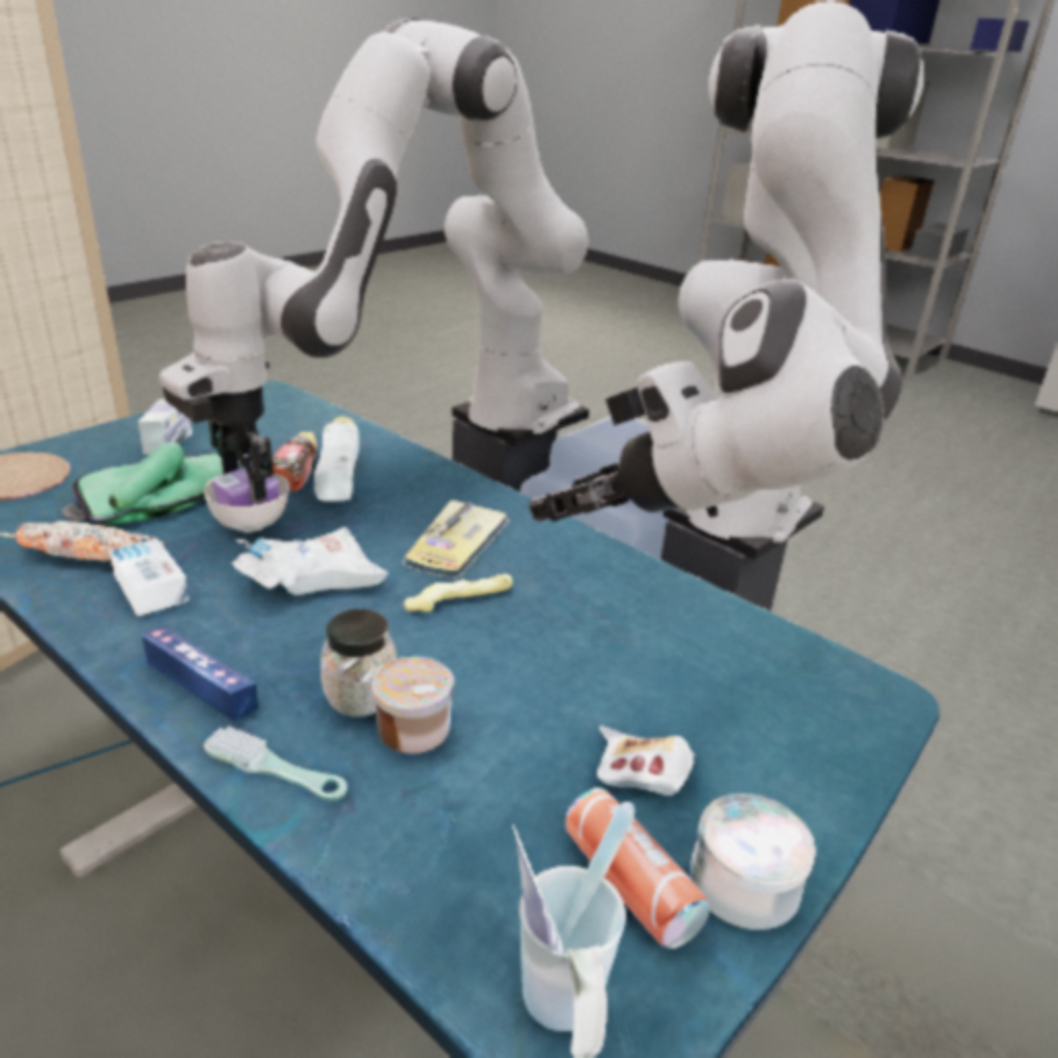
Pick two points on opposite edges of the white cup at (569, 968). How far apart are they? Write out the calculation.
Physical size ≈ 6.6 cm
Endpoints: (523, 968), (611, 968)
Size in the image = 611 - 523 = 88 px
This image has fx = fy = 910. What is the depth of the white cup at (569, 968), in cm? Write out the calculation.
Distance = focal length · physical size / size in the image = 910 · 6.6 / 88 = 68.2 cm
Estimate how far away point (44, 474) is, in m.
1.42
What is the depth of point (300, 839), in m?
0.85
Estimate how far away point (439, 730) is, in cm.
95.6
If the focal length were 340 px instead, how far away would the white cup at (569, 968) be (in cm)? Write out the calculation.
Distance = focal length · physical size / size in the image = 340 · 6.6 / 88 = 25.5 cm
